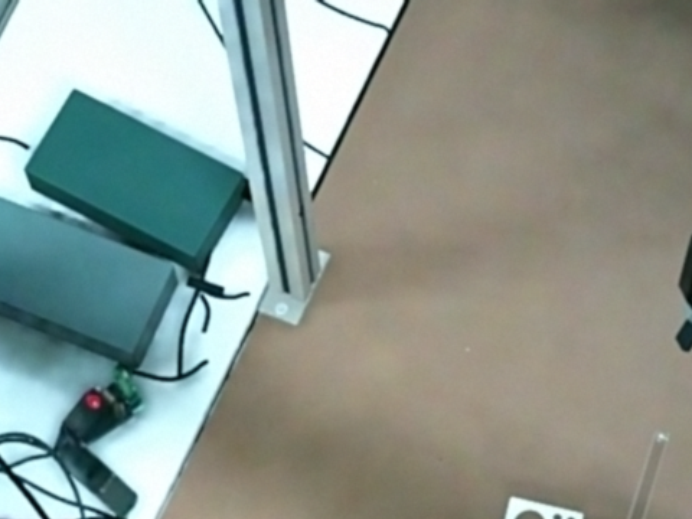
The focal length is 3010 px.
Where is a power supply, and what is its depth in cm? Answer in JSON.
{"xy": [84, 175], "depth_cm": 301.3}
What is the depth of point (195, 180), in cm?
300.6
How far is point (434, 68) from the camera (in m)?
3.08
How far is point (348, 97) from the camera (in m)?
3.08
